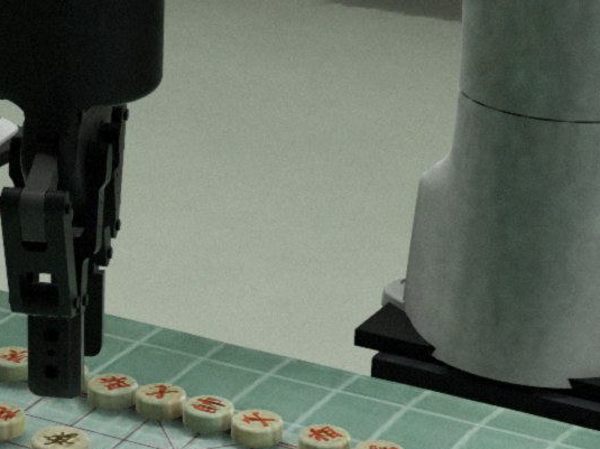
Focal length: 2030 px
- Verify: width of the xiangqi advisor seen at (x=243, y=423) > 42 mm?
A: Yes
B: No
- B: No
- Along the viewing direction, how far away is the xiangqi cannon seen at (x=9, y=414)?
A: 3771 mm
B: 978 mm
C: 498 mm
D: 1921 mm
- B: 978 mm
